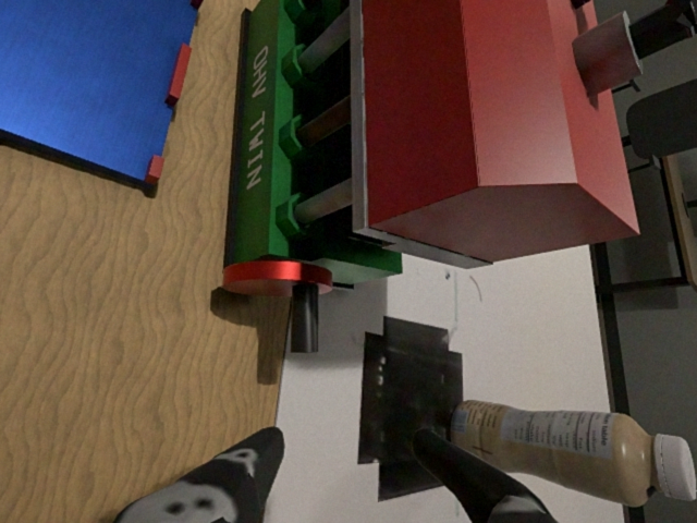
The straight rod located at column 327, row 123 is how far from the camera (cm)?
21.0 centimetres
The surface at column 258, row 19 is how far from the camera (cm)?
27.6 centimetres
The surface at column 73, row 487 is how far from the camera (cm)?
17.8 centimetres
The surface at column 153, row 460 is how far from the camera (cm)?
20.2 centimetres
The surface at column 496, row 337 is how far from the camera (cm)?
47.9 centimetres
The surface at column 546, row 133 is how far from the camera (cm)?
11.9 centimetres
